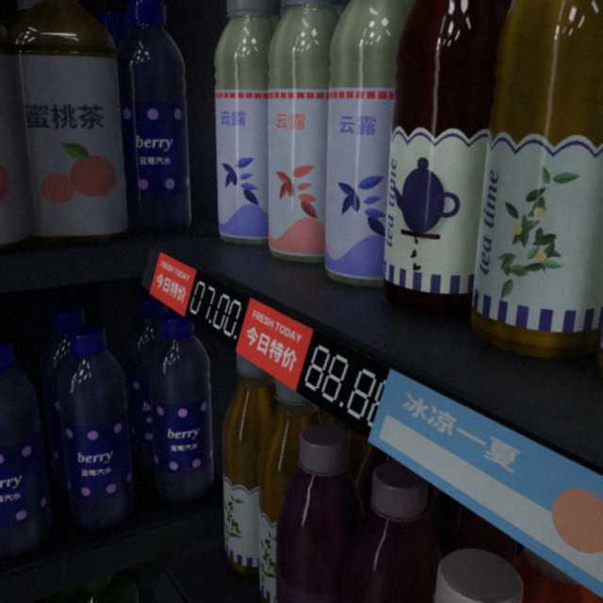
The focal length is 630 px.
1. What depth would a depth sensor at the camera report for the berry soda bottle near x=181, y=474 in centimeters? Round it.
69 centimeters
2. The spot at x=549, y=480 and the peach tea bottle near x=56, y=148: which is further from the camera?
The peach tea bottle near x=56, y=148
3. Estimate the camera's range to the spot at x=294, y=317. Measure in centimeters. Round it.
33 centimeters
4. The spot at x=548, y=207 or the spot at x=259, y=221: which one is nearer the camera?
The spot at x=548, y=207
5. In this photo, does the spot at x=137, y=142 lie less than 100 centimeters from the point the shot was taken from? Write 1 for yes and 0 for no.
1
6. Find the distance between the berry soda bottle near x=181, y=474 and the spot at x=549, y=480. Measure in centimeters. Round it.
55 centimeters
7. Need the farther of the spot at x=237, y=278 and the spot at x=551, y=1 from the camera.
The spot at x=237, y=278
